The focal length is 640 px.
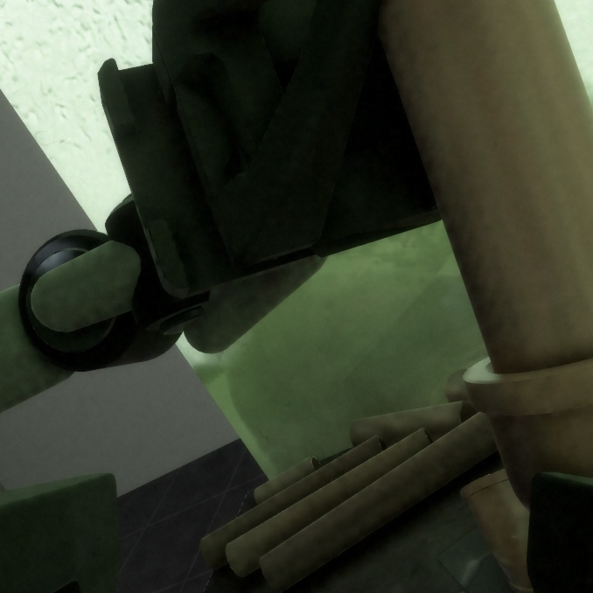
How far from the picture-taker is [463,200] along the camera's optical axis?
3.68 inches

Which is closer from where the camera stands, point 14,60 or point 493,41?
point 493,41

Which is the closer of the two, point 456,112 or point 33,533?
point 33,533

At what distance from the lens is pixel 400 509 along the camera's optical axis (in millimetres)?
417

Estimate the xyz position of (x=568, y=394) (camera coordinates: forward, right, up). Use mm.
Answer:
(84, 36, -13)

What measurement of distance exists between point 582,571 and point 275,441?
521 mm

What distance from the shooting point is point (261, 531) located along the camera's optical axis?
18.28 inches

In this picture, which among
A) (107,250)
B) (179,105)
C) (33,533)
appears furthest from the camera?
(107,250)

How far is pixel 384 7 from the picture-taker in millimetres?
97

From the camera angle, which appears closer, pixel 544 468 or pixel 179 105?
pixel 544 468

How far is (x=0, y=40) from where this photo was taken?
49.1 cm

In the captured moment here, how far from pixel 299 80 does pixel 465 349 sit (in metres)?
0.426

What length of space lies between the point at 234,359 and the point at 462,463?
220 mm

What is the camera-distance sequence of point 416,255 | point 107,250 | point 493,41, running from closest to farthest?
1. point 493,41
2. point 107,250
3. point 416,255

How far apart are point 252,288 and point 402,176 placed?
8.6 centimetres

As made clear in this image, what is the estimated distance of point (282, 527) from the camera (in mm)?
458

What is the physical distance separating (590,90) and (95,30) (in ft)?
1.171

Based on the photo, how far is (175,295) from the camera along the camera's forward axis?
0.169 metres

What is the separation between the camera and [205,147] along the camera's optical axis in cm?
14.7

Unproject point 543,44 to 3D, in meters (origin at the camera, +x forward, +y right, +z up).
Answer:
(0.088, 0.034, 0.035)

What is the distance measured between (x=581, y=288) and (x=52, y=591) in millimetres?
73

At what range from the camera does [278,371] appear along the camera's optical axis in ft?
1.804

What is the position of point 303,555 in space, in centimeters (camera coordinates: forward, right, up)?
(41.9, 0.4, -17.0)
